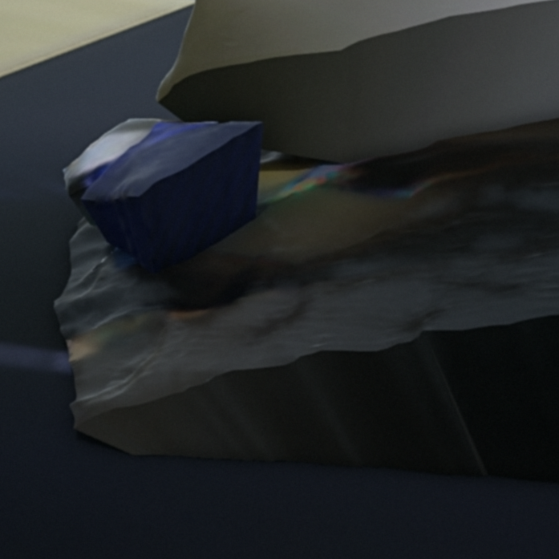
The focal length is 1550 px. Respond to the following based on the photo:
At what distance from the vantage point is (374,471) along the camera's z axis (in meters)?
0.496

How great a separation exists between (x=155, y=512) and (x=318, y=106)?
0.182 meters

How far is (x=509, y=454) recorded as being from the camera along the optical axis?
0.488 metres

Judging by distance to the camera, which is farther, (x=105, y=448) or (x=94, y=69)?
(x=94, y=69)

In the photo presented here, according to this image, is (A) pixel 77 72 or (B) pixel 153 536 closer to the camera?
(B) pixel 153 536

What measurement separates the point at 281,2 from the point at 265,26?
1.2 centimetres

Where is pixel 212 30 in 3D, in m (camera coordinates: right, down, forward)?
(-0.026, -0.097, 0.601)

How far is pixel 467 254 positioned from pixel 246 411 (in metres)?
0.091

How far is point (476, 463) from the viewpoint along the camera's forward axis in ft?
1.611

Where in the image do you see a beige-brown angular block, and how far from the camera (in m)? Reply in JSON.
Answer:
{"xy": [388, 73], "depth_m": 0.573}

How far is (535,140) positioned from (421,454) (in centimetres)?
14.0

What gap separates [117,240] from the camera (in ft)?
1.944

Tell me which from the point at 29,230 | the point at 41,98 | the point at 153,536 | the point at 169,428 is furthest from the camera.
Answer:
the point at 41,98

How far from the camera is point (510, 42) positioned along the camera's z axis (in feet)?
1.853

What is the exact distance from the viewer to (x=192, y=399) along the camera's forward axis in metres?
0.501

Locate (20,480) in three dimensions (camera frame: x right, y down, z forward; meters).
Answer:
(-0.082, 0.064, 0.493)

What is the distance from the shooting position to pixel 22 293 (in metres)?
0.609

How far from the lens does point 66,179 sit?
63.3 centimetres
